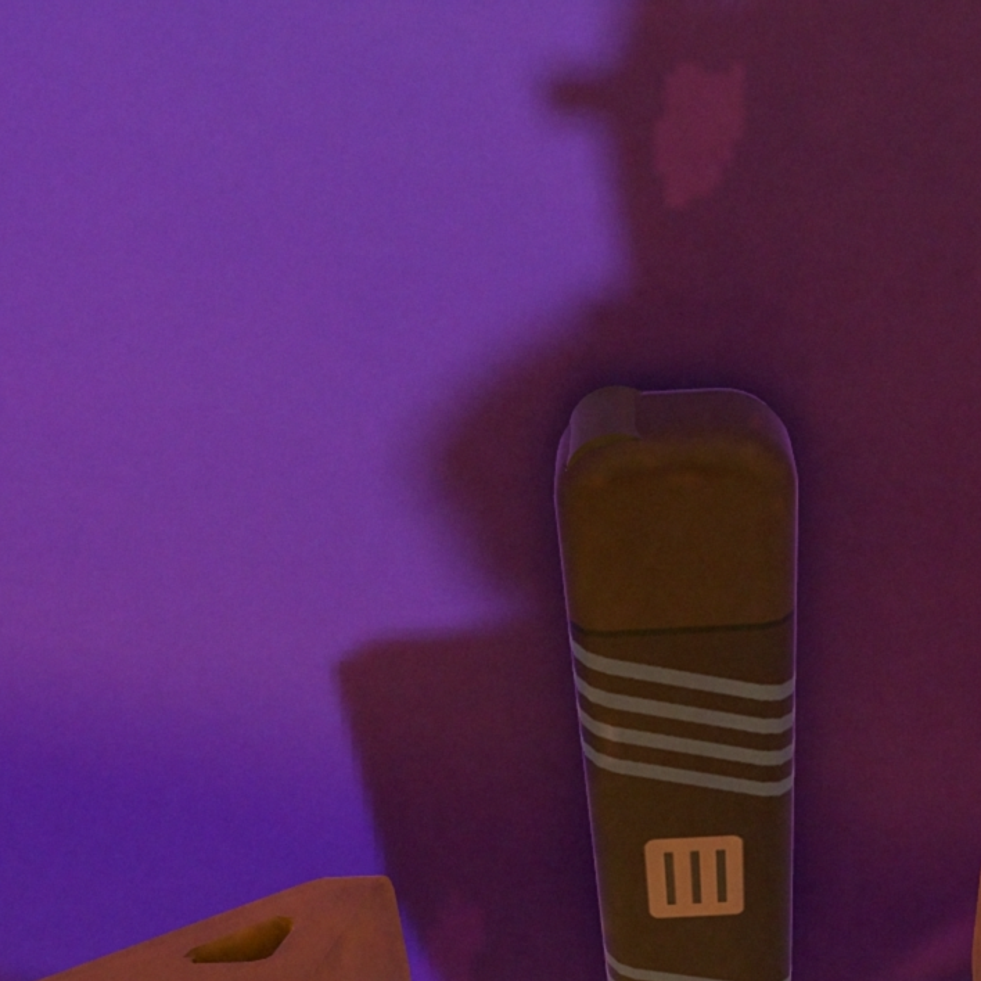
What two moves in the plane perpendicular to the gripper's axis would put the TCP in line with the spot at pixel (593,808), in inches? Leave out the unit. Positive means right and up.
(-0.4, -0.6)

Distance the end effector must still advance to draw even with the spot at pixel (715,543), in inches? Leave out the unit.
1.0

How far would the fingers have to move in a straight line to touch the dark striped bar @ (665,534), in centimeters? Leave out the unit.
3.2

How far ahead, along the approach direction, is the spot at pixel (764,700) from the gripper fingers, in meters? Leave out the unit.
0.027

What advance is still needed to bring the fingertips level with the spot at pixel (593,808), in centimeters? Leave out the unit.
3.0

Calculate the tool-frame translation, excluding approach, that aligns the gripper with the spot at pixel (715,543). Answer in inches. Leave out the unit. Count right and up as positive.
(0.1, 0.7)

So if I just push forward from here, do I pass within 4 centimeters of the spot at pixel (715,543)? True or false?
true

